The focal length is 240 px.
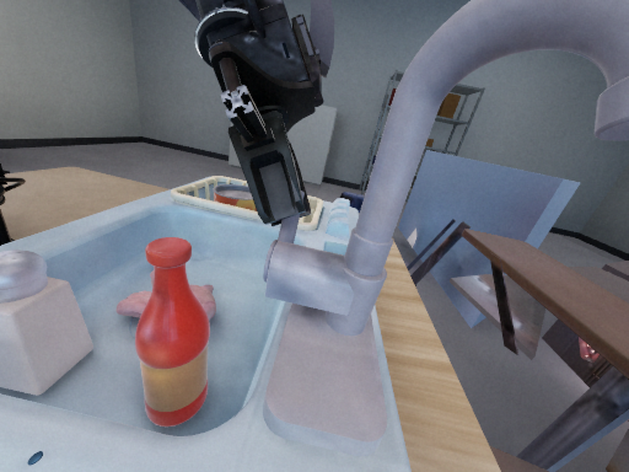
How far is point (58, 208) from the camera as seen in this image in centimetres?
44.4

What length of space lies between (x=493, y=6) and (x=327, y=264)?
0.11 metres

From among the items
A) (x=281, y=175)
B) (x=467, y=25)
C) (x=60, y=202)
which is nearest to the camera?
(x=467, y=25)

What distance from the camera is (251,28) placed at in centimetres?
12.6

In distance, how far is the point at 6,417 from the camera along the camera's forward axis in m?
0.09

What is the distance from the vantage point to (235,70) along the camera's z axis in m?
0.09

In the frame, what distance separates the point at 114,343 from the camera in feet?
0.58

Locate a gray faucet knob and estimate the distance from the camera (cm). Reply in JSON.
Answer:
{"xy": [289, 236], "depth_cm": 13.6}

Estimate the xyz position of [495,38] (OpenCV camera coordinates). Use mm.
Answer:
(51, -56, 68)

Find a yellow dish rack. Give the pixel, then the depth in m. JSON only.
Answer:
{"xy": [210, 204], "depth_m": 0.284}

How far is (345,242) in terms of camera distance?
10.99 inches

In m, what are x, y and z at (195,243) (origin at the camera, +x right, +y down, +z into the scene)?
(-0.142, 0.010, 0.289)

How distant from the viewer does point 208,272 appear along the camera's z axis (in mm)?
270

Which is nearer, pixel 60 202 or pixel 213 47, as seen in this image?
pixel 213 47

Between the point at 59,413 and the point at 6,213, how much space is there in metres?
0.53

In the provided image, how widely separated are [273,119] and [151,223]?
222mm

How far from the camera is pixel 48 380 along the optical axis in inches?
5.50

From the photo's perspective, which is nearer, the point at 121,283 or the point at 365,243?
the point at 365,243

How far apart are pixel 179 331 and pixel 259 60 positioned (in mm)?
140
